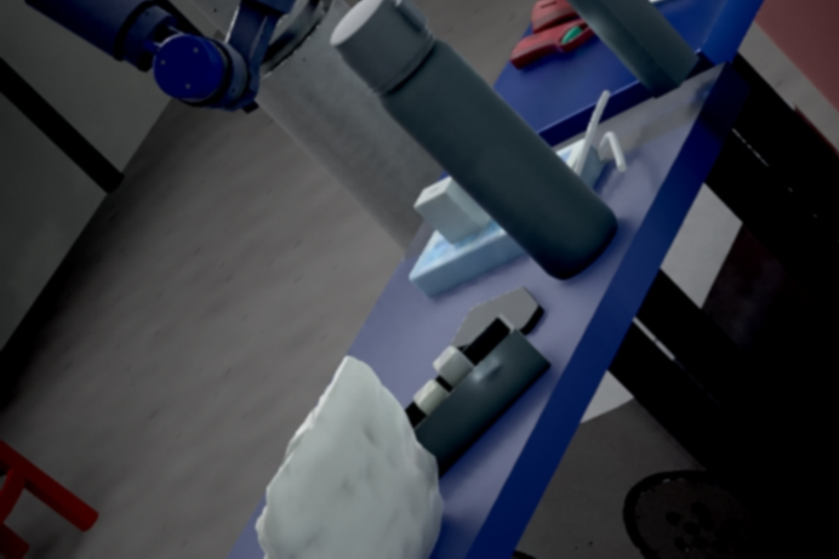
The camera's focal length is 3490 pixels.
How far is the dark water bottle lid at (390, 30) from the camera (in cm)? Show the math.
True span ≈ 8.1 cm
Edges: (351, 70), (415, 6)
Apparent span = sqrt((415 - 351)^2 + (70 - 6)^2) = 91 px
Depth = focal length * true span / apparent span = 3490 * 8.1 / 91 = 310.6 cm
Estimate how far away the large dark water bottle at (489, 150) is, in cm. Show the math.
True span ≈ 24.4 cm
Edges: (412, 72), (597, 258)
Apparent span = sqrt((597 - 412)^2 + (258 - 72)^2) = 262 px
Depth = focal length * true span / apparent span = 3490 * 24.4 / 262 = 325.0 cm
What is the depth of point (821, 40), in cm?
438.4
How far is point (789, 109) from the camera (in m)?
3.384
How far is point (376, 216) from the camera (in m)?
4.263
